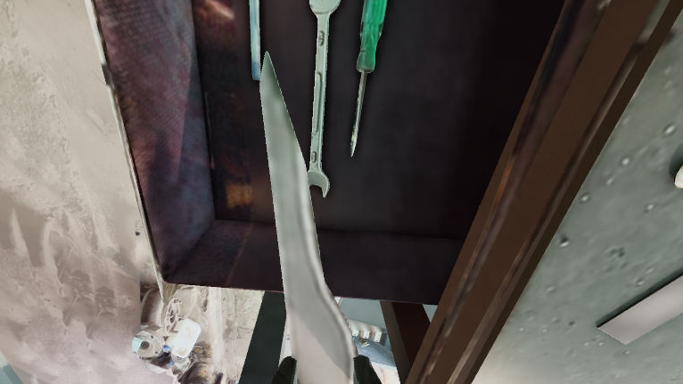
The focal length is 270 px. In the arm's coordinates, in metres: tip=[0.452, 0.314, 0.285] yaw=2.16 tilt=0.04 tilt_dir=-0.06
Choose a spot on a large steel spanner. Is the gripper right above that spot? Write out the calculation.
Large steel spanner: at (325, 12)
Going straight down, the gripper lands at: (324, 170)
Gap right in the image ≈ 0.004 m
Gap up in the image ≈ 0.146 m
Image right, in the arm's axes = (cos(yaw), sin(yaw)) = (cos(2.16), sin(2.16)) = (-0.556, 0.831)
Image up, in the arm's axes = (-sin(yaw), cos(yaw)) = (-0.831, -0.556)
Move = gap right × image right + gap up × image up = 0.004 × (-0.556, 0.831) + 0.146 × (-0.831, -0.556) = (-0.124, -0.078) m
Goal = tip + move = (0.452, 0.314) + (-0.124, -0.078) = (0.328, 0.236) m
Distance to move = √((-0.124)² + (-0.078)²) = 0.146 m
Lined up (within 0.02 m)? 0.146 ≥ 0.02, so no
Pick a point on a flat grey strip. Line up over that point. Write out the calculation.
Flat grey strip: at (637, 321)
Going straight down, the gripper lands at: (324, 170)
Gap right in the image ≈ 0.153 m
Gap up in the image ≈ -0.020 m
Image right, in the arm's axes = (cos(yaw), sin(yaw)) = (cos(2.16), sin(2.16)) = (-0.556, 0.831)
Image up, in the arm's axes = (-sin(yaw), cos(yaw)) = (-0.831, -0.556)
Move = gap right × image right + gap up × image up = 0.153 × (-0.556, 0.831) + (-0.020) × (-0.831, -0.556) = (-0.068, 0.138) m
Goal = tip + move = (0.452, 0.314) + (-0.068, 0.138) = (0.384, 0.452) m
Distance to move = √((-0.068)² + 0.138²) = 0.154 m
Lined up already (within 0.02 m)? 0.154 ≥ 0.02, so no
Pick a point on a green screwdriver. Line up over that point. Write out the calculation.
Green screwdriver: at (370, 11)
Going straight down, the gripper lands at: (324, 170)
Gap right in the image ≈ 0.042 m
Gap up in the image ≈ 0.143 m
Image right, in the arm's axes = (cos(yaw), sin(yaw)) = (cos(2.16), sin(2.16)) = (-0.556, 0.831)
Image up, in the arm's axes = (-sin(yaw), cos(yaw)) = (-0.831, -0.556)
Move = gap right × image right + gap up × image up = 0.042 × (-0.556, 0.831) + 0.143 × (-0.831, -0.556) = (-0.142, -0.045) m
Goal = tip + move = (0.452, 0.314) + (-0.142, -0.045) = (0.310, 0.269) m
Distance to move = √((-0.142)² + (-0.045)²) = 0.149 m
Lined up already (within 0.02 m)? 0.149 ≥ 0.02, so no
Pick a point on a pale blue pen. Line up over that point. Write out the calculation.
Pale blue pen: at (256, 74)
Going straight down, the gripper lands at: (324, 170)
Gap right in the image ≈ -0.065 m
Gap up in the image ≈ 0.101 m
Image right, in the arm's axes = (cos(yaw), sin(yaw)) = (cos(2.16), sin(2.16)) = (-0.556, 0.831)
Image up, in the arm's axes = (-sin(yaw), cos(yaw)) = (-0.831, -0.556)
Move = gap right × image right + gap up × image up = -0.065 × (-0.556, 0.831) + 0.101 × (-0.831, -0.556) = (-0.048, -0.110) m
Goal = tip + move = (0.452, 0.314) + (-0.048, -0.110) = (0.404, 0.204) m
Distance to move = √((-0.048)² + (-0.110)²) = 0.120 m
Lined up already (within 0.02 m)? 0.120 ≥ 0.02, so no
